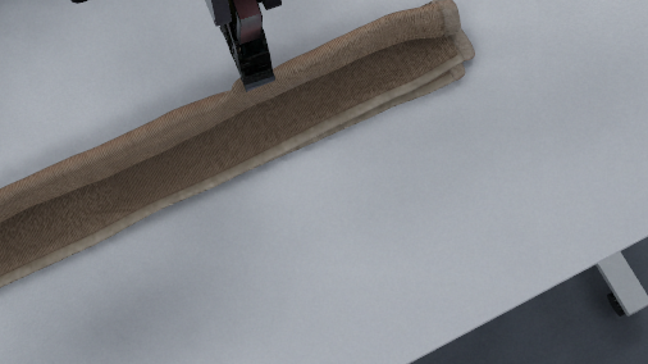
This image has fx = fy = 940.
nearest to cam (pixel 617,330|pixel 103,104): pixel 103,104
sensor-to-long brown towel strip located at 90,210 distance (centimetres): 93
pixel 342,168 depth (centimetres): 91
